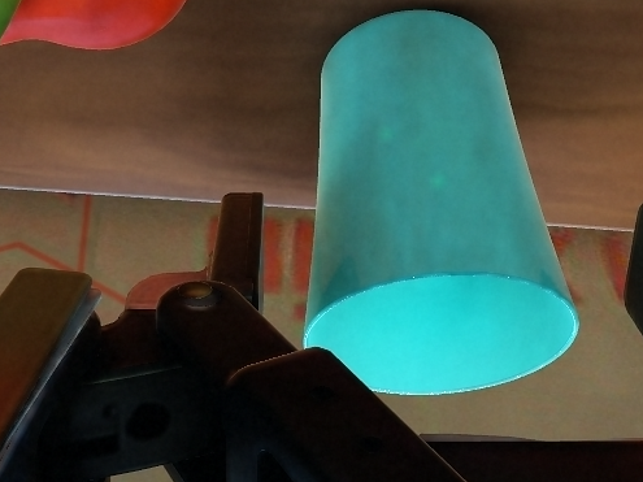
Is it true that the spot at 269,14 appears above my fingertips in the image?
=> Yes
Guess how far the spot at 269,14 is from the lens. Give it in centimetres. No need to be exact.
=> 19 cm
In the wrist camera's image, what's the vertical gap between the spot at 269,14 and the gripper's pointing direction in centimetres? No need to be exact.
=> Up: 4 cm
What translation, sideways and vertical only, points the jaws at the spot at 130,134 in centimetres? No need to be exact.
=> Left: 7 cm, up: 0 cm
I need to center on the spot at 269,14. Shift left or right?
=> Left
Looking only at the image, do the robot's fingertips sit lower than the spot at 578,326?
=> No
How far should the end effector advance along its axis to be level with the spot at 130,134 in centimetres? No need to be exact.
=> 5 cm
